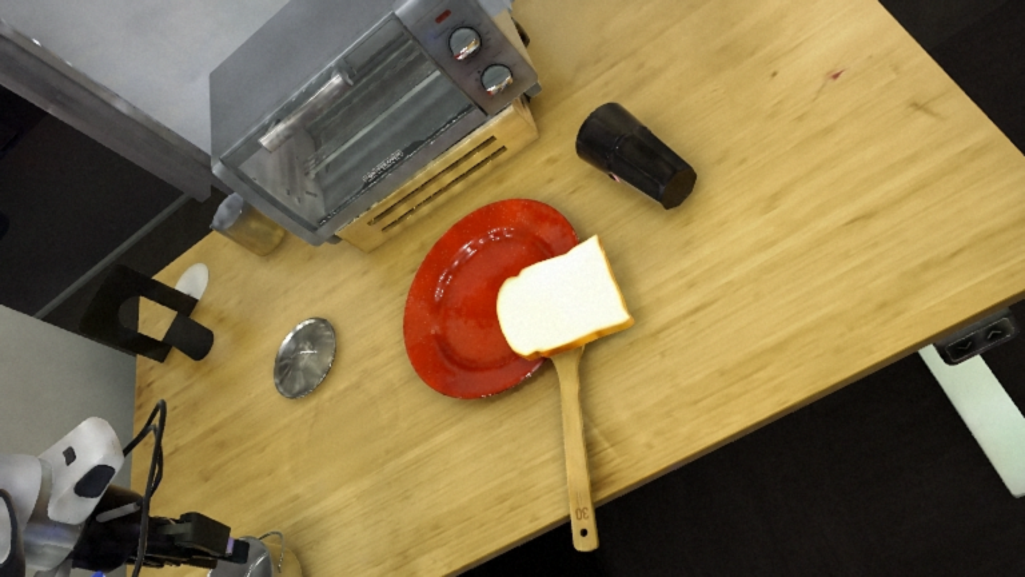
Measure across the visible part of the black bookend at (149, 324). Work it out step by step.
Physical size ≈ 11.9 cm
Endpoints: (136, 353), (167, 286)
Apparent size = √((167 - 136)² + (353 - 286)²) = 74 px
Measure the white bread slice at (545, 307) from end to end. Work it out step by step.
Physical size ≈ 13.3 cm
Endpoints: (500, 326), (615, 279)
Apparent size = √((615 - 500)² + (326 - 279)²) = 124 px
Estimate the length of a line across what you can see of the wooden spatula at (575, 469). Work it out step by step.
Physical size ≈ 19.9 cm
Endpoints: (567, 351), (581, 551)
Apparent size = √((581 - 567)² + (551 - 351)²) = 200 px
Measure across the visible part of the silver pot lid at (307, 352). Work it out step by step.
Physical size ≈ 11.9 cm
Endpoints: (285, 396), (324, 319)
Apparent size = √((324 - 285)² + (396 - 319)²) = 86 px
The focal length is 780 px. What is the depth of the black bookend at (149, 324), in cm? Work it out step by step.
Depth = focal length × physical size / apparent size = 780 × 11.9 / 74 = 125.4 cm
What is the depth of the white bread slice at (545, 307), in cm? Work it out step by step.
Depth = focal length × physical size / apparent size = 780 × 13.3 / 124 = 83.7 cm
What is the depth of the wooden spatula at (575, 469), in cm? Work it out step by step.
Depth = focal length × physical size / apparent size = 780 × 19.9 / 200 = 77.6 cm
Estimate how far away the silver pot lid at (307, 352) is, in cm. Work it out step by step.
Depth = focal length × physical size / apparent size = 780 × 11.9 / 86 = 107.9 cm
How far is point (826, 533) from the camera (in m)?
1.374
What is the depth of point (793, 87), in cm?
83.7
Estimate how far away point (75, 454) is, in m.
0.664
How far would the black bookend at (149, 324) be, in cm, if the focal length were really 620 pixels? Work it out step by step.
Depth = focal length × physical size / apparent size = 620 × 11.9 / 74 = 99.7 cm
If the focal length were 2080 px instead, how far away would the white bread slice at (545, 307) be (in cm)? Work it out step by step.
Depth = focal length × physical size / apparent size = 2080 × 13.3 / 124 = 223.1 cm
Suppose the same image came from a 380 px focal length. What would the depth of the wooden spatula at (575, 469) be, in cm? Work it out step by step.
Depth = focal length × physical size / apparent size = 380 × 19.9 / 200 = 37.8 cm
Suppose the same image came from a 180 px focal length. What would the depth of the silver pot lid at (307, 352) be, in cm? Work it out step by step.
Depth = focal length × physical size / apparent size = 180 × 11.9 / 86 = 24.9 cm
